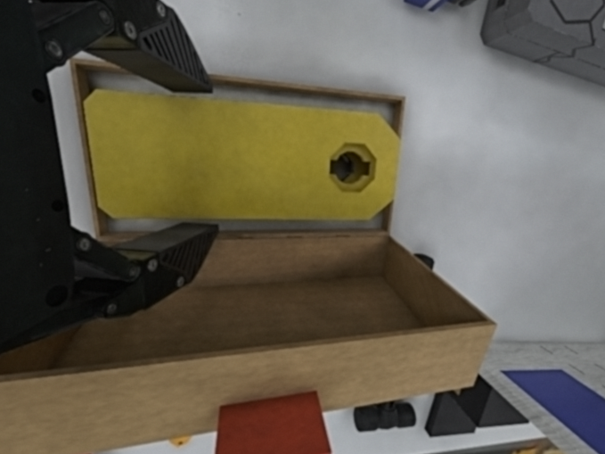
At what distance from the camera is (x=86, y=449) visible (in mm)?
114

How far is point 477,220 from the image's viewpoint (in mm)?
274

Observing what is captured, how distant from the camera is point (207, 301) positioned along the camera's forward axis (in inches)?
8.13

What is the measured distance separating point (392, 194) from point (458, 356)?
0.348 ft

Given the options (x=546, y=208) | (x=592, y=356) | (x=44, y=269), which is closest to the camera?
(x=44, y=269)

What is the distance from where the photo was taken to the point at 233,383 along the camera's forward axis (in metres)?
0.115

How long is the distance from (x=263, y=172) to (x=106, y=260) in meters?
0.098

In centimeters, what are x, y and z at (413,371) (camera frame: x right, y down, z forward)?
(5.9, 7.5, 13.4)

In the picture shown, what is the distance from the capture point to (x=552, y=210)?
29.0cm

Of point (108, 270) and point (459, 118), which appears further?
point (459, 118)

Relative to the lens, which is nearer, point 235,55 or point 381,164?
point 381,164

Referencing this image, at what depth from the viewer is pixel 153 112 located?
0.157 meters

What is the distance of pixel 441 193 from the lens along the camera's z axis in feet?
0.850

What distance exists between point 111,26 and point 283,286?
0.614 feet

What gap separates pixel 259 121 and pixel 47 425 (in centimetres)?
16.8

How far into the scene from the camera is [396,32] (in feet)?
0.709

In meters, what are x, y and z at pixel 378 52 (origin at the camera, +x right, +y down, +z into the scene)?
(0.065, -0.146, 0.217)
